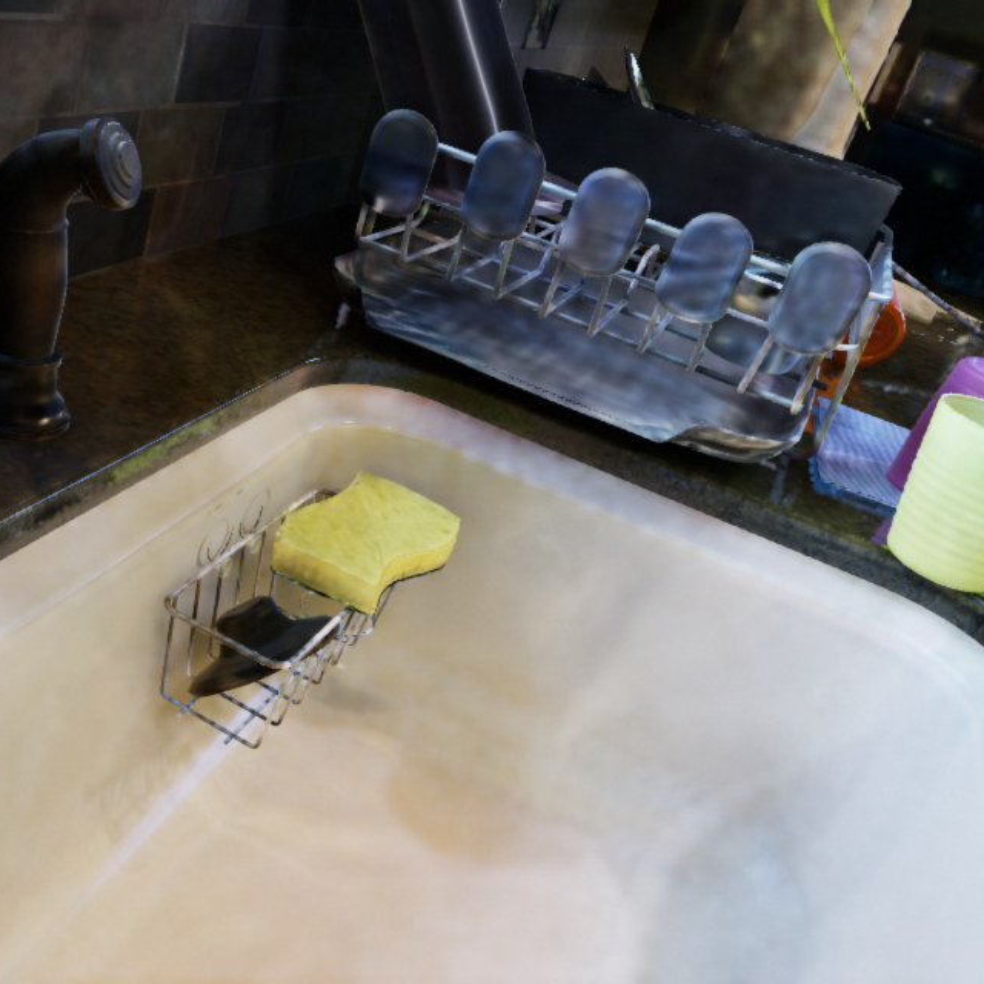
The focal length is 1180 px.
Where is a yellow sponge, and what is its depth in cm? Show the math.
Pixel: (383, 538)
Endpoints: (296, 511), (430, 571)
Size in pixels = √((430 - 296)² + (571 - 511)²) = 147 px
Physical size ≈ 8.2 cm
Depth = focal length × physical size / size in pixels = 1180 × 8.2 / 147 = 65.8 cm
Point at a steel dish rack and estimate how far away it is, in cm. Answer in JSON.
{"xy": [618, 323], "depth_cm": 85.3}
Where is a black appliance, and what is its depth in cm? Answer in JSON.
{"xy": [967, 223], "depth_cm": 142.2}
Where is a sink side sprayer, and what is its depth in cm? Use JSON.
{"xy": [56, 157], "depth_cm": 44.7}
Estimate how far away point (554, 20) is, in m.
1.33
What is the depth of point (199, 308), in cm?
69.6
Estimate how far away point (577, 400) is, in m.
0.68
